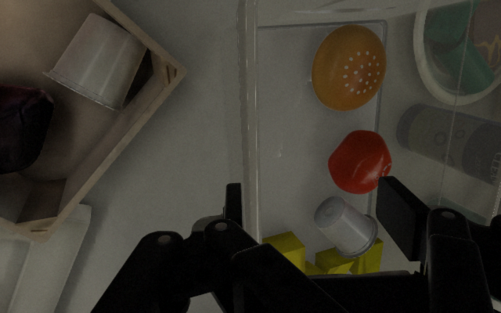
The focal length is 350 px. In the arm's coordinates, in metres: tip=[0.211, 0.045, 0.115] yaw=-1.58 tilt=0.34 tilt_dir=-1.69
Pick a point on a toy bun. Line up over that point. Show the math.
Toy bun: at (343, 65)
Spot straight below the gripper: (227, 125)
Gap right in the picture ≈ 0.092 m
Gap up in the picture ≈ 0.043 m
Picture right, in the arm's axes = (cos(yaw), sin(yaw)) = (cos(-1.58), sin(-1.58)) = (-0.009, -1.000)
Picture up, in the arm's axes = (-sin(yaw), cos(yaw)) = (1.000, -0.009)
Move = gap right × picture right + gap up × picture up = 0.092 × (-0.009, -1.000) + 0.043 × (1.000, -0.009) = (0.042, -0.092) m
Target = tip + move = (0.211, 0.045) + (0.042, -0.092) = (0.253, -0.047) m
Distance to move = √(0.042² + (-0.092)²) = 0.101 m
Lined up before the move (within 0.02 m)? 0.101 ≥ 0.02, so no
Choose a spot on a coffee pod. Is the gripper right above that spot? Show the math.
Coffee pod: at (100, 57)
Spot straight below the gripper: (227, 125)
Gap right in the picture ≈ -0.084 m
Gap up in the picture ≈ 0.063 m
Picture right, in the arm's axes = (cos(yaw), sin(yaw)) = (cos(-1.58), sin(-1.58)) = (-0.009, -1.000)
Picture up, in the arm's axes = (-sin(yaw), cos(yaw)) = (1.000, -0.009)
Move = gap right × picture right + gap up × picture up = -0.084 × (-0.009, -1.000) + 0.063 × (1.000, -0.009) = (0.064, 0.083) m
Target = tip + move = (0.211, 0.045) + (0.064, 0.083) = (0.275, 0.128) m
Distance to move = √(0.064² + 0.083²) = 0.105 m
Lined up (within 0.02 m)? 0.105 ≥ 0.02, so no
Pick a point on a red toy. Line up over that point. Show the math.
Red toy: at (366, 149)
Spot straight below the gripper: (227, 125)
Gap right in the picture ≈ 0.112 m
Gap up in the picture ≈ -0.028 m
Picture right, in the arm's axes = (cos(yaw), sin(yaw)) = (cos(-1.58), sin(-1.58)) = (-0.009, -1.000)
Picture up, in the arm's axes = (-sin(yaw), cos(yaw)) = (1.000, -0.009)
Move = gap right × picture right + gap up × picture up = 0.112 × (-0.009, -1.000) + (-0.028) × (1.000, -0.009) = (-0.029, -0.112) m
Target = tip + move = (0.211, 0.045) + (-0.029, -0.112) = (0.182, -0.067) m
Distance to move = √((-0.029)² + (-0.112)²) = 0.116 m
Lined up before the move (within 0.02 m)? 0.116 ≥ 0.02, so no
